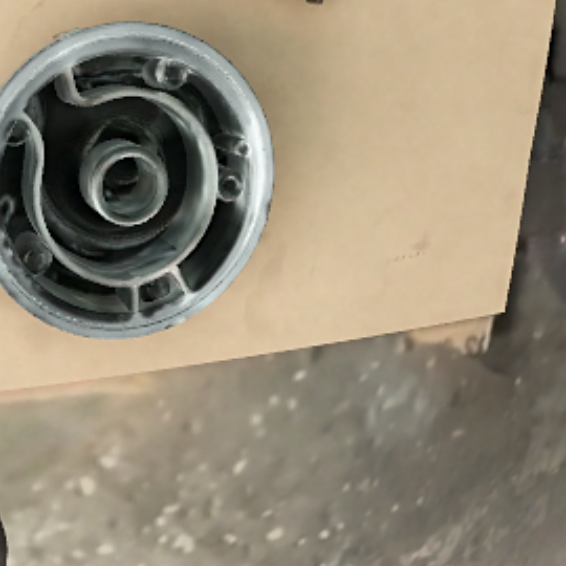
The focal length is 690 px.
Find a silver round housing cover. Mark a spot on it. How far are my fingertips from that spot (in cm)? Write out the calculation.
Where the fingertips would meet: pixel (294, 516), depth ≈ 9.8 cm
Silver round housing cover: pixel (147, 128), depth ≈ 24.3 cm
Forward = object depth - fingertip depth = 24.3 - 9.8 = 14.5 cm
Right of the fingertips ≈ -4.9 cm
Down from the fingertips ≈ -8.6 cm
Straight-line distance = √(forward² + right² + down²) = √(14.5² + (-4.9)² + (-8.6)²) = 17.6 cm
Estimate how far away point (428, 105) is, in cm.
31.7
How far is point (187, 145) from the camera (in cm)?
24.8
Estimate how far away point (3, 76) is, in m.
0.22
